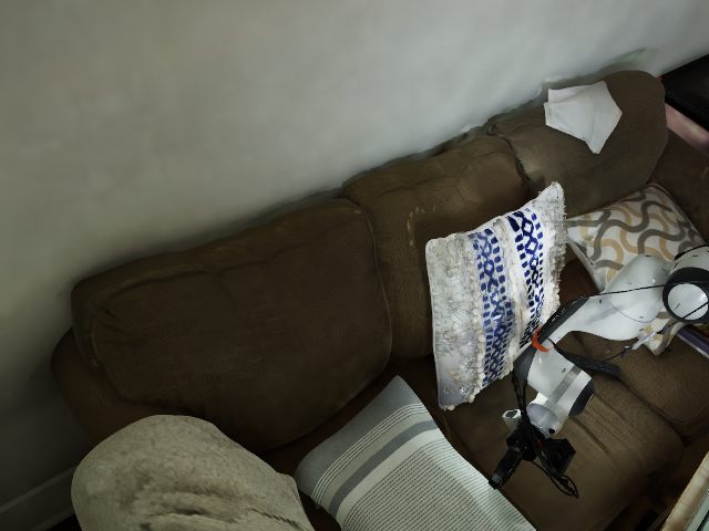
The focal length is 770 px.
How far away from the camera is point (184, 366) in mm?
1560

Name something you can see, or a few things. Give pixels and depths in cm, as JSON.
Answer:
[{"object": "white fringed pillow", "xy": [506, 263], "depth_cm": 187.2}, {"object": "brown couch cushion", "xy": [289, 304], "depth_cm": 168.9}, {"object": "white cloth", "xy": [563, 112], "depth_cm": 222.2}]

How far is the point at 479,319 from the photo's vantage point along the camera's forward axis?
6.105 ft

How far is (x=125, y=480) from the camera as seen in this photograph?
1314 mm

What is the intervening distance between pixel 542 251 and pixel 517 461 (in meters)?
0.546

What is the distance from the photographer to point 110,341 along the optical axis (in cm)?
149.9

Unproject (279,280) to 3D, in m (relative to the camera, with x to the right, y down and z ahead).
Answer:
(-0.164, 0.033, 1.681)

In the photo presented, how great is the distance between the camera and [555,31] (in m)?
2.187

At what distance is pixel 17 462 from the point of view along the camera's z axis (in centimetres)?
182.2

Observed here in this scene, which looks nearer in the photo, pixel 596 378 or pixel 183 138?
pixel 183 138

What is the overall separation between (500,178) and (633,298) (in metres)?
0.701

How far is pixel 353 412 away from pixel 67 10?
1180mm

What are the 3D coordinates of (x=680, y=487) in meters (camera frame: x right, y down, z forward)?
(1.042, 0.709, 2.454)

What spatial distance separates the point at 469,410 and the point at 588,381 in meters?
0.391

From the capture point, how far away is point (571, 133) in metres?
2.210

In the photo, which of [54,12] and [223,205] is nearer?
[54,12]

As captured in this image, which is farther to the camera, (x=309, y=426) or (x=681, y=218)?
(x=681, y=218)

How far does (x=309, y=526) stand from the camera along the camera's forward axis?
1463 mm
